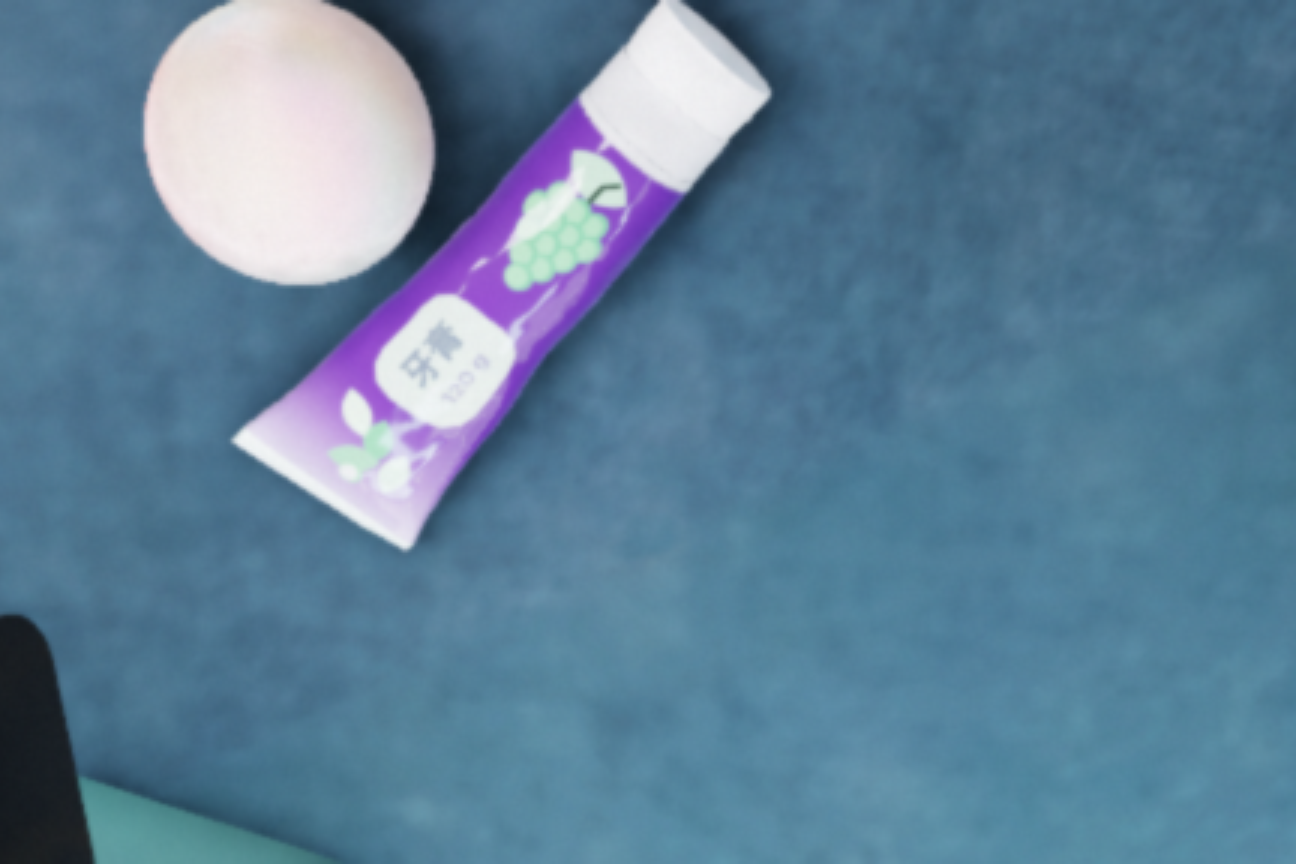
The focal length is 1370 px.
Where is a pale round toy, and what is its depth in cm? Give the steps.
Position in the image: (256, 100)
Endpoints: (144, 142), (435, 142)
Size in the image = 435 − 144 = 291 px
Real size ≈ 6.1 cm
Depth = focal length × real size / size in the image = 1370 × 6.1 / 291 = 28.7 cm
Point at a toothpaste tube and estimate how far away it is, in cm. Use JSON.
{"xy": [475, 325], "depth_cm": 33.2}
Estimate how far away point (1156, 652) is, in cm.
39.1
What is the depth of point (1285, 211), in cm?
34.6
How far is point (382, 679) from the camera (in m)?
0.40
